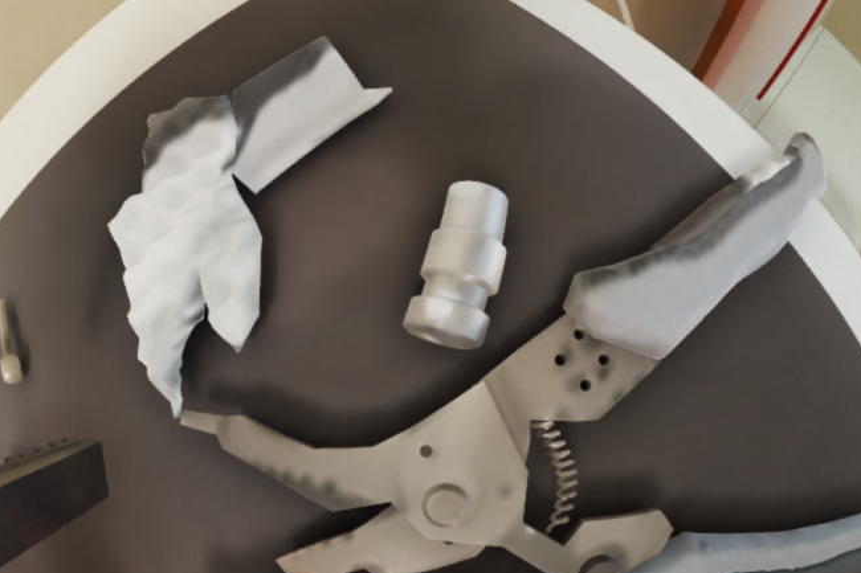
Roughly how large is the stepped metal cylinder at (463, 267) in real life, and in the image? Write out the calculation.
Physical size ≈ 3.5 cm
Edges: (439, 343), (491, 185)
Apparent size = sqrt((491 - 439)^2 + (343 - 185)^2) = 166 px
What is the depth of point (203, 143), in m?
0.108
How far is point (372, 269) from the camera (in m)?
0.098
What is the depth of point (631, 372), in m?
0.076
